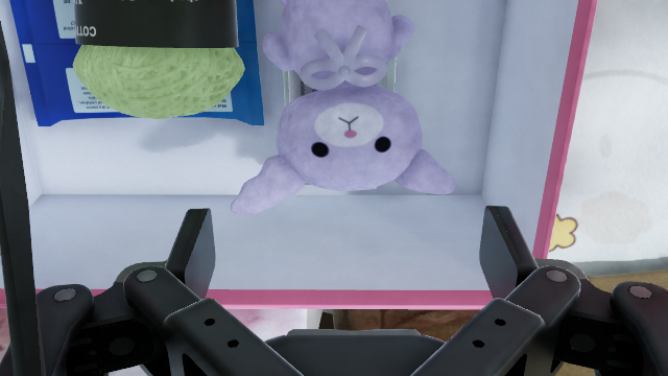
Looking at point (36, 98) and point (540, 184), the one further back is point (36, 98).
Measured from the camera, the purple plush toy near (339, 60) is 27.0 centimeters away.
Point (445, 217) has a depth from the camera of 36.0 centimeters.
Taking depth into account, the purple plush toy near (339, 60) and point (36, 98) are 18.6 centimeters apart.
